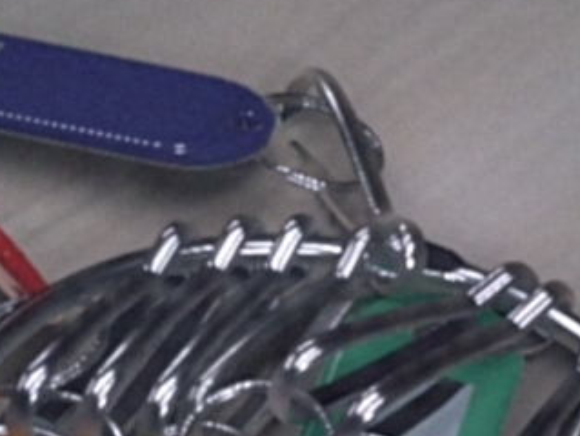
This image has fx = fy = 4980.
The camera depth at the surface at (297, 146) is 0.58 metres.
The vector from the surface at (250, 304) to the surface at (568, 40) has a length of 0.07 metres.
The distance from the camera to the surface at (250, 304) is 0.55 metres.
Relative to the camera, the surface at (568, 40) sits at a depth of 0.60 metres.
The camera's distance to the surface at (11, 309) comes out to 0.55 metres.
